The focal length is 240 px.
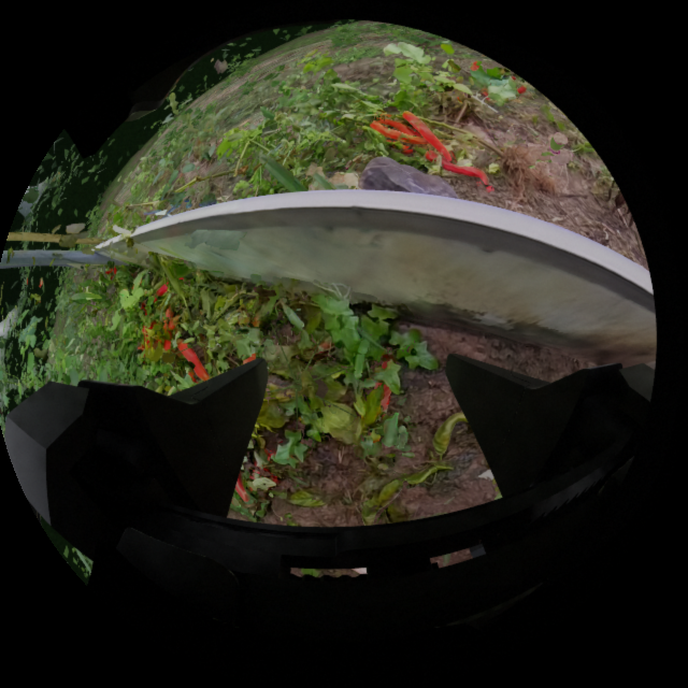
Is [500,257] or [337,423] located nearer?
[500,257]

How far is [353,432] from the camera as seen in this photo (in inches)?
9.58

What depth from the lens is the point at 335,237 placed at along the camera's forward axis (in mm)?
134

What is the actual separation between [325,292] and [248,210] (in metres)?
0.146

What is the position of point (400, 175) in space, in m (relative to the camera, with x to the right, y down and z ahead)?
(0.061, -0.181, 0.214)

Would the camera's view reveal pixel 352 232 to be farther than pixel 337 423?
No

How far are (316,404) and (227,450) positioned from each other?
0.190 meters

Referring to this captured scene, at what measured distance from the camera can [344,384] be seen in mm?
269

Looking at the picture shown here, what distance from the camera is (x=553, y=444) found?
0.155ft

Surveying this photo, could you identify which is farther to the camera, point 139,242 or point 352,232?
point 139,242

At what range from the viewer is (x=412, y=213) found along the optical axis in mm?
90

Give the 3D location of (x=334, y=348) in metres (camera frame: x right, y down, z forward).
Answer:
(-0.010, 0.005, 0.271)

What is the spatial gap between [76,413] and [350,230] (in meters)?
0.133

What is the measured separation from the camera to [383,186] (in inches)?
8.88

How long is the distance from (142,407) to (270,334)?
0.739ft

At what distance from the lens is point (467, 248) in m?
0.102

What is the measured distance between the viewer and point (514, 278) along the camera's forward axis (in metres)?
0.110
